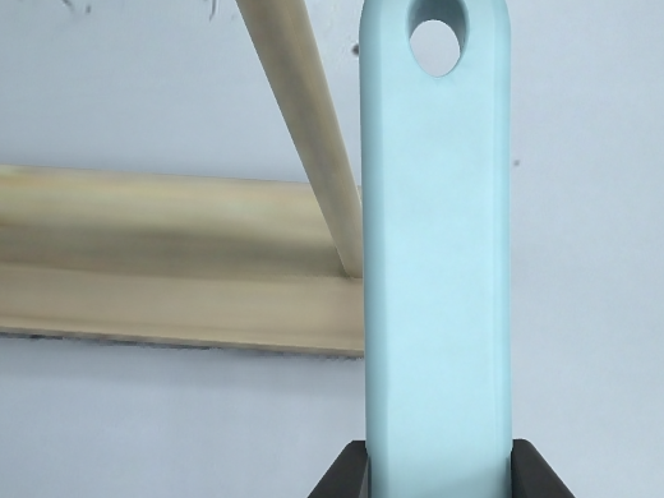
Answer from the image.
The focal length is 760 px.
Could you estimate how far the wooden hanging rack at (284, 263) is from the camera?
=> 34.8 centimetres
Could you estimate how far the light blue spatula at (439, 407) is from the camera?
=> 9.8 centimetres
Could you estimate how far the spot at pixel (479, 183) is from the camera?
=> 10.4 centimetres
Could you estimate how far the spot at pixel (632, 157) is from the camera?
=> 36.2 centimetres
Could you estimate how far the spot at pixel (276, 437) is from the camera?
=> 33.8 centimetres
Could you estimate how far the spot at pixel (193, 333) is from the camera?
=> 34.2 centimetres
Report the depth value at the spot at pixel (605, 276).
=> 34.2 centimetres
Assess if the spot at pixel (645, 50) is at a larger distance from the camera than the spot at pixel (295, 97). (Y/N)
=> Y
